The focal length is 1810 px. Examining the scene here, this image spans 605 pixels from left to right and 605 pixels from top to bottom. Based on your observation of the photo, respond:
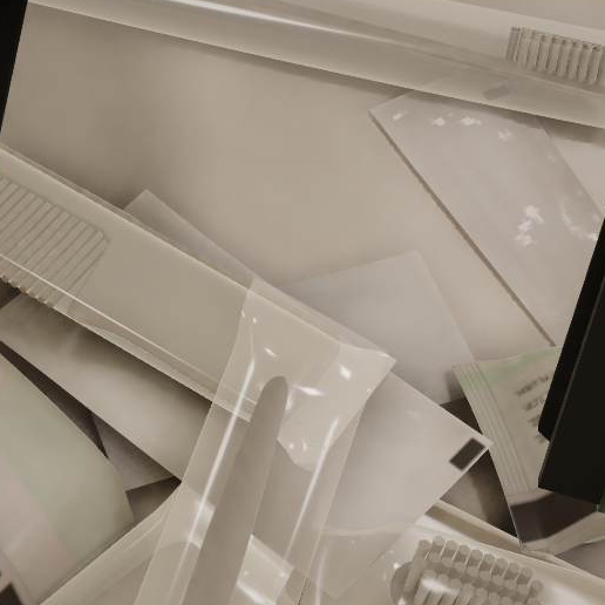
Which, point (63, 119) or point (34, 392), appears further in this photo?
point (63, 119)

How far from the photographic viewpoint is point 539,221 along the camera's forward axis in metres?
0.399

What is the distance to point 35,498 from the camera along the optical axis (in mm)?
332

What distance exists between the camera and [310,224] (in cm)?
39.6

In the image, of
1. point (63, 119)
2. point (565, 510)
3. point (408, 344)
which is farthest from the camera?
point (63, 119)

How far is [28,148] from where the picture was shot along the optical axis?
15.67 inches

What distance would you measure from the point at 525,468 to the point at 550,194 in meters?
0.075

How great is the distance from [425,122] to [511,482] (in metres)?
0.097

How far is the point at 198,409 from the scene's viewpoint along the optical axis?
1.158ft

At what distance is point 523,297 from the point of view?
0.389 meters

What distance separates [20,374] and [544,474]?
0.163m

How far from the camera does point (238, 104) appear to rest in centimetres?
41.2

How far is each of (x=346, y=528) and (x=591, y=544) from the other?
5.3cm

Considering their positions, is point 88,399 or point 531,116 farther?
point 531,116

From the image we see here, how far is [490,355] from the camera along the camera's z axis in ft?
1.253

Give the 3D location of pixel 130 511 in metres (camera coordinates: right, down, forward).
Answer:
(-0.033, 0.040, 0.348)

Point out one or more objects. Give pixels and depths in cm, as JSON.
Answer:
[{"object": "clear wrapped toothbrush", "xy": [264, 534], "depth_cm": 32.2}]

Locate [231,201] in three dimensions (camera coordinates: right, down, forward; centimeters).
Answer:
(-1.6, -2.2, 39.7)
